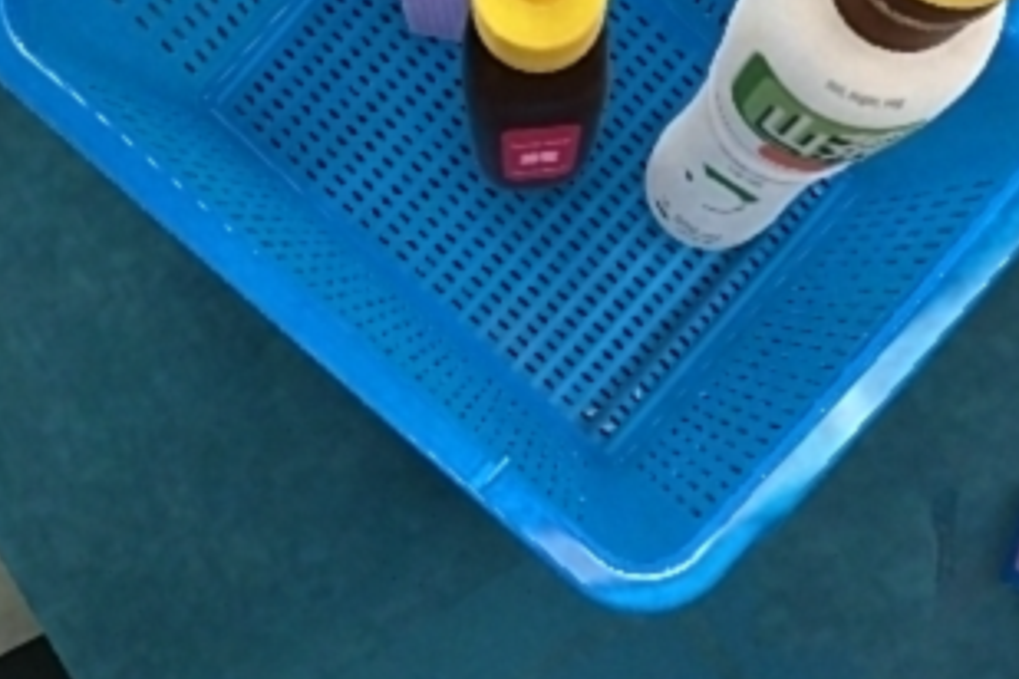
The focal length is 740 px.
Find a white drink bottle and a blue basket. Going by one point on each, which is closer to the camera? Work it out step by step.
White drink bottle: at (845, 67), depth: about 18.4 cm
Blue basket: at (981, 153), depth: about 29.9 cm
Depths: 18.4 < 29.9
Closer: white drink bottle
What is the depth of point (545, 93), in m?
0.25
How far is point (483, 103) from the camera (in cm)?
26.1
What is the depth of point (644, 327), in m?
0.37
